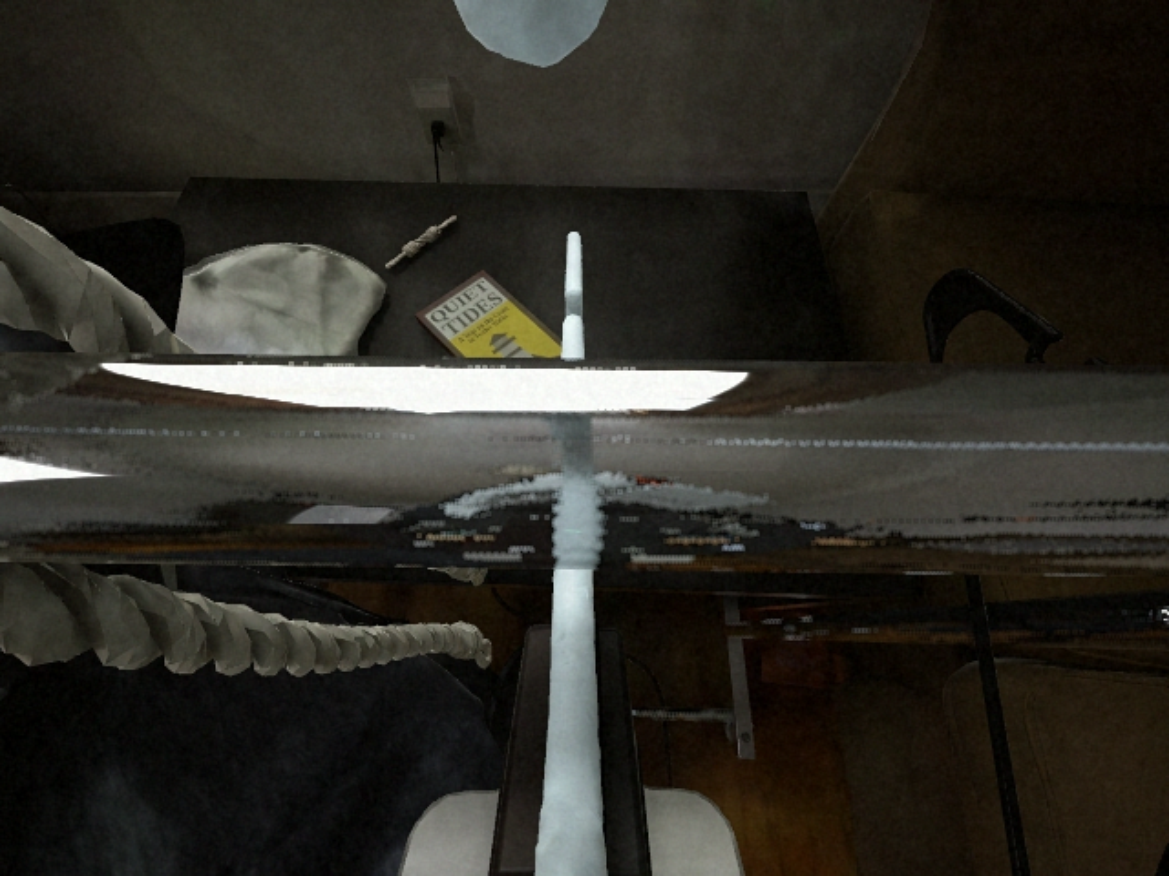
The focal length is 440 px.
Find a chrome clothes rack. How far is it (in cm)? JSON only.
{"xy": [1047, 449], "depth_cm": 3.4}
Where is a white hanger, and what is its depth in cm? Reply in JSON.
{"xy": [565, 834], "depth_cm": 4.3}
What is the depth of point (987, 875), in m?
0.42
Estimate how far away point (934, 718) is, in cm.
54.2
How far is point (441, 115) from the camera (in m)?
0.91
